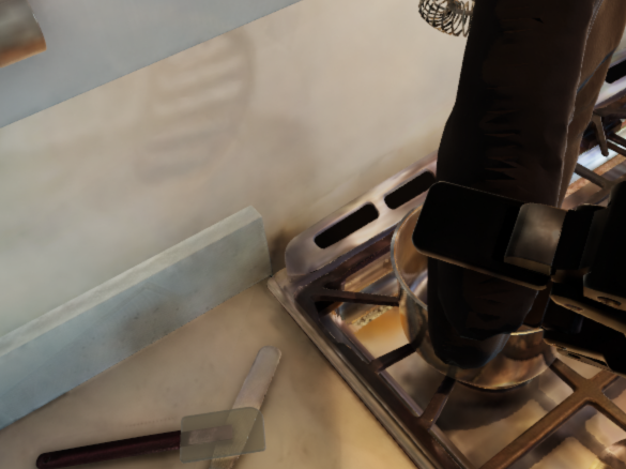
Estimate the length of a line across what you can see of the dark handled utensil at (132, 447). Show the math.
True size ~ 23.4 cm
Edges: (36, 462), (264, 427)
Apparent size = sqrt((264 - 36)**2 + (462 - 427)**2) = 231 px
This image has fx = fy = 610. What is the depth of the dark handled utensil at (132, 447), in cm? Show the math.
Depth = focal length * true size / apparent size = 610 * 23.4 / 231 = 61.8 cm
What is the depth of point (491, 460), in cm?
51.7
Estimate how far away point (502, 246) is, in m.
0.174
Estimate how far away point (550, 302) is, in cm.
22.9
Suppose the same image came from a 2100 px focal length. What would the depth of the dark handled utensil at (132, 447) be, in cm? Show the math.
Depth = focal length * true size / apparent size = 2100 * 23.4 / 231 = 212.7 cm
